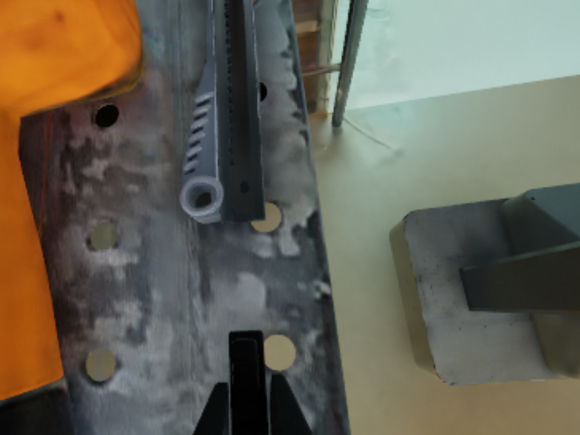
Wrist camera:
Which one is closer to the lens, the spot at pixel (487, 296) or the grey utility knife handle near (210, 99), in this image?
The grey utility knife handle near (210, 99) is closer.

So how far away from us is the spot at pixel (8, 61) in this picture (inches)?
About 4.2 inches.

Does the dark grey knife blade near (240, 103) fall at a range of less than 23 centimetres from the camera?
yes

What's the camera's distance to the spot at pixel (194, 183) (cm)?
The spot at pixel (194, 183) sits about 12.9 centimetres away.

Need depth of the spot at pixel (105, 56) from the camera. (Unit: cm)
Maybe 11.6 centimetres.

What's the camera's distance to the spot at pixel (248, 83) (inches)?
Close to 5.4 inches.

